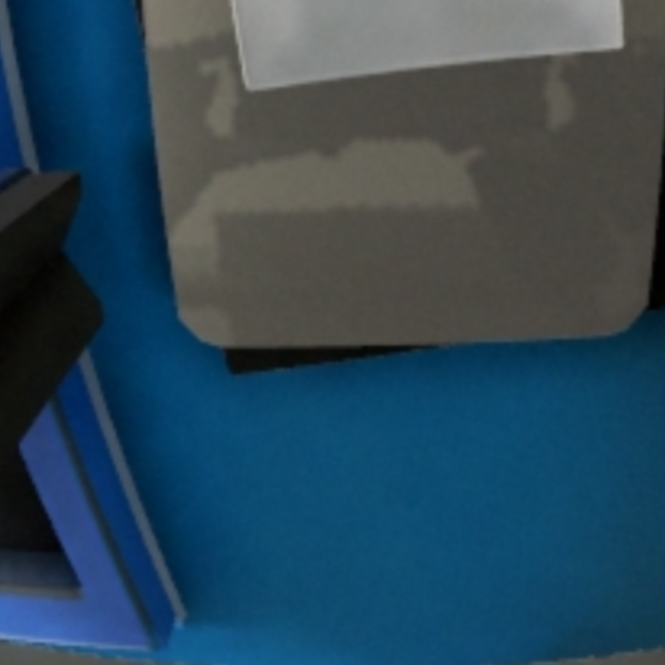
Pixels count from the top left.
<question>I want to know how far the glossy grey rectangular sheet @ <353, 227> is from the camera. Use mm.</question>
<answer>~107 mm.</answer>
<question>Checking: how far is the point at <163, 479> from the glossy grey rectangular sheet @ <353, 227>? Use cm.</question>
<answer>~6.5 cm.</answer>
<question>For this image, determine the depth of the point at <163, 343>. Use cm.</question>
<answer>~12.6 cm.</answer>
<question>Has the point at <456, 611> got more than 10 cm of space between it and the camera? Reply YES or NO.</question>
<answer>YES.</answer>
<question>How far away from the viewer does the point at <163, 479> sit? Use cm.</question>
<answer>~13.9 cm.</answer>
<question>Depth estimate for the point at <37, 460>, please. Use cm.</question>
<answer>~12.0 cm.</answer>
